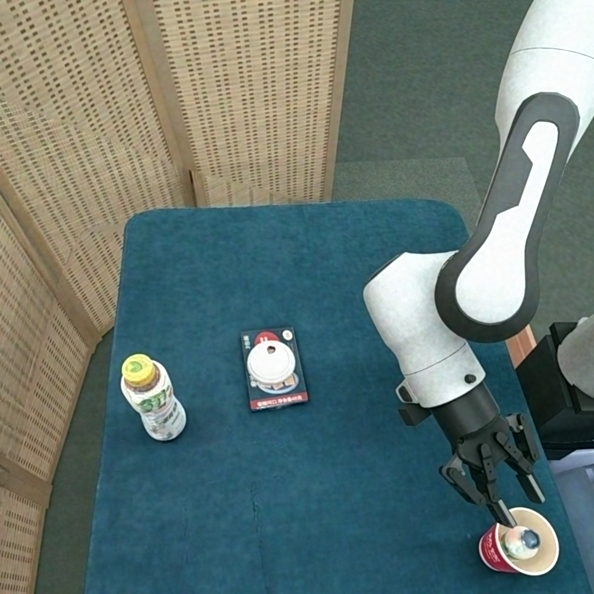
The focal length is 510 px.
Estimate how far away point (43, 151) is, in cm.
116.9
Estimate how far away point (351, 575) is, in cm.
73.3
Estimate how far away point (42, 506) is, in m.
1.406
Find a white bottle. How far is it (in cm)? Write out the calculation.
Pixel: (159, 406)
Opposite edges: (138, 411), (173, 393)
Size in the image = √((173 - 138)² + (411 - 393)²) = 39 px
Physical size ≈ 5.3 cm
Depth = focal length · physical size / size in the image = 510 · 5.3 / 39 = 69.3 cm
